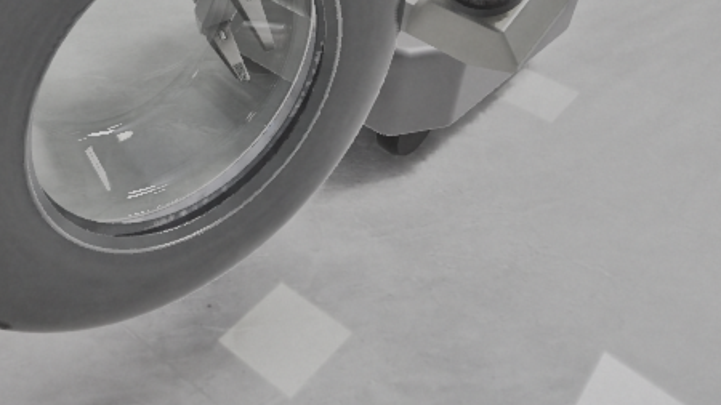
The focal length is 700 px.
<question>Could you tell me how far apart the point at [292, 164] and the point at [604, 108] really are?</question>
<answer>94.4 cm.</answer>
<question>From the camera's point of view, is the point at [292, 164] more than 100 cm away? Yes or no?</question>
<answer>No.</answer>
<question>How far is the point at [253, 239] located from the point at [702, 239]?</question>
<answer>82.9 cm.</answer>
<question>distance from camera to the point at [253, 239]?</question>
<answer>70.4 cm.</answer>
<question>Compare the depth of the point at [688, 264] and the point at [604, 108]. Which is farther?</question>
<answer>The point at [604, 108].</answer>
